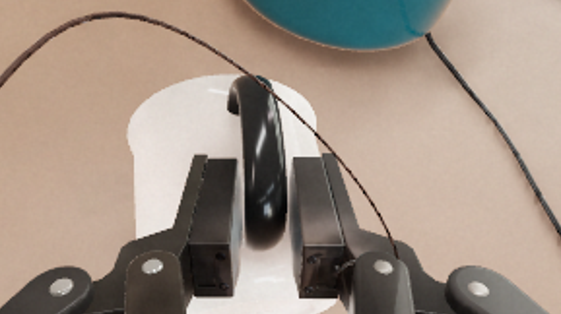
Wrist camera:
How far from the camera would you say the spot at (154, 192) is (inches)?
approx. 6.6 in

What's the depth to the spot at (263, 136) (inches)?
approx. 5.1 in

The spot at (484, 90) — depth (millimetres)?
approx. 410 mm

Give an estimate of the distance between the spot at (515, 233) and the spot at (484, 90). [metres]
approx. 0.150 m

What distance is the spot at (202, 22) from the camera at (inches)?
approx. 14.7 in

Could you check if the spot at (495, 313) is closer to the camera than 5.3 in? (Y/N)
Y

